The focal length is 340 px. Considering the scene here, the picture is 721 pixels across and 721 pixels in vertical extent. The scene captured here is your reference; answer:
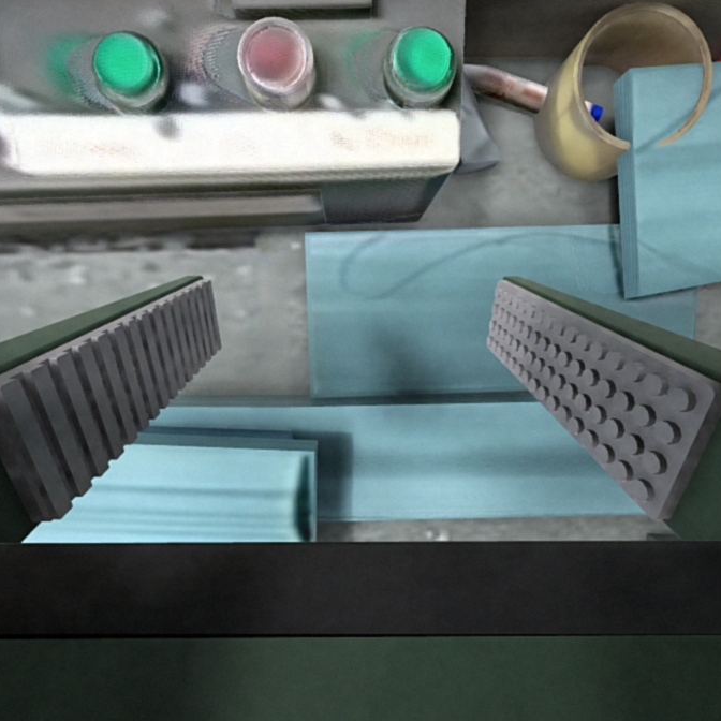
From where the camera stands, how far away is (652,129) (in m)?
0.197

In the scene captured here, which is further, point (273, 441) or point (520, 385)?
point (520, 385)

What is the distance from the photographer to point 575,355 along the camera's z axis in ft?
0.221

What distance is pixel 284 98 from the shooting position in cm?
13.9

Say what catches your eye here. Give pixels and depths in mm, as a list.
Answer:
- beige tape roll (557,122): 214 mm
- marker (532,94): 222 mm
- pink-topped cylinder (270,67): 135 mm
- green-topped cylinder (129,56): 133 mm

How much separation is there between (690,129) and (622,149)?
0.042 meters

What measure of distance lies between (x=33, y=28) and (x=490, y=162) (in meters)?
0.240

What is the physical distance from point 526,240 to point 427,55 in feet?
0.414

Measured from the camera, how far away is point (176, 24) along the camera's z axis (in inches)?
5.62

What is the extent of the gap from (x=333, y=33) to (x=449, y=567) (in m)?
0.200

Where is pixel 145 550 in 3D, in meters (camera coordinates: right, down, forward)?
(-0.013, 0.011, 0.021)

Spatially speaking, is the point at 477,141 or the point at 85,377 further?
the point at 477,141

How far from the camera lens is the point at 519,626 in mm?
18

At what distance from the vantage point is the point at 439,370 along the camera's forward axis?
0.229m

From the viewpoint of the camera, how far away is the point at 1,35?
0.141 meters

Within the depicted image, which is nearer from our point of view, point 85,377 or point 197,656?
point 197,656

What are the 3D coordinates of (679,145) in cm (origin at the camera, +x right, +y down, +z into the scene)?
(18.7, -12.7, 20.1)

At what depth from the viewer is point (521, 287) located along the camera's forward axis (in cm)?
9.2
